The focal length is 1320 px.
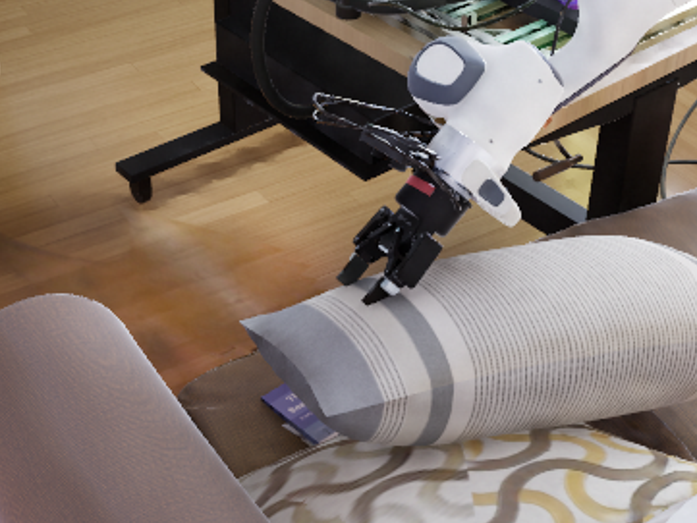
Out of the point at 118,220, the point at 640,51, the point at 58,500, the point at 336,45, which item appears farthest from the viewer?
the point at 118,220

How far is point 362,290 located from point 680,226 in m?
0.685

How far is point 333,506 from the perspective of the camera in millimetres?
1388

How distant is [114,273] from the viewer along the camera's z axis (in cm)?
269.9

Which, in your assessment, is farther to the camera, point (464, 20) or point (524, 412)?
point (464, 20)

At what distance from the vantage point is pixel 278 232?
110.85 inches

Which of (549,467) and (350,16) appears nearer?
(549,467)

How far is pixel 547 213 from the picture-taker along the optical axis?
2.237m

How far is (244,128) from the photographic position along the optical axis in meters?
2.928

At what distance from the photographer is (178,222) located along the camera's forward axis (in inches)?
111.85

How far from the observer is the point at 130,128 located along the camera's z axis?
10.328 ft

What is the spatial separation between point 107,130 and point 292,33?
809 mm

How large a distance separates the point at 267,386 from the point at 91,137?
1.552 metres

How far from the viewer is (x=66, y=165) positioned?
301.9 cm

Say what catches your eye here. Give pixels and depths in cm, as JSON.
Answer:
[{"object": "gray striped pillow", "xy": [634, 296], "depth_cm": 145.8}]

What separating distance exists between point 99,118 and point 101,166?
0.215m

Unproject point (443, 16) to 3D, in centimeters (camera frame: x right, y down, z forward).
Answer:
(13.7, -35.6, 192.5)

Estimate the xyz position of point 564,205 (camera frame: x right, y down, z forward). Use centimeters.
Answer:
(36.2, -9.4, 222.9)
